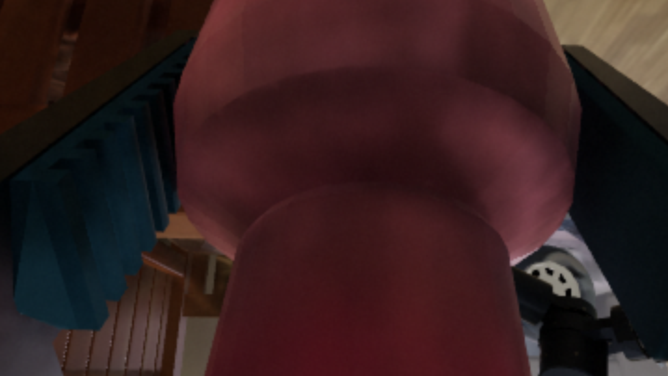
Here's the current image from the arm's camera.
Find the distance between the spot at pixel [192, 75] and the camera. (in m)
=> about 0.058 m
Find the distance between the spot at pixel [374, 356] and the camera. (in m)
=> about 0.036 m
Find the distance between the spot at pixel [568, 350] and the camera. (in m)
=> about 0.578 m
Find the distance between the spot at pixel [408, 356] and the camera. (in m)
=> about 0.036 m
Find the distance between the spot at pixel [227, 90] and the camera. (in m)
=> about 0.051 m
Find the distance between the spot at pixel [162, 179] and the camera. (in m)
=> about 0.066 m
